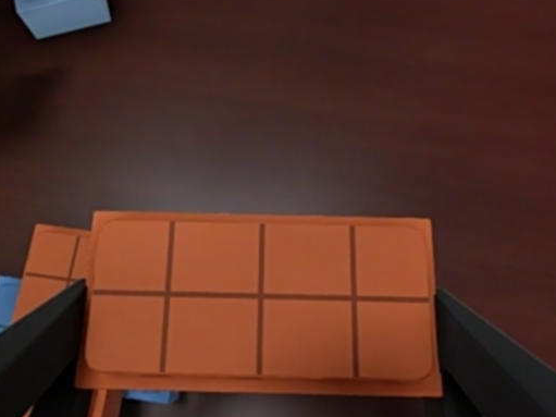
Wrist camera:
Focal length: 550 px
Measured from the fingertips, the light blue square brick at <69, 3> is 16.1 centimetres away.
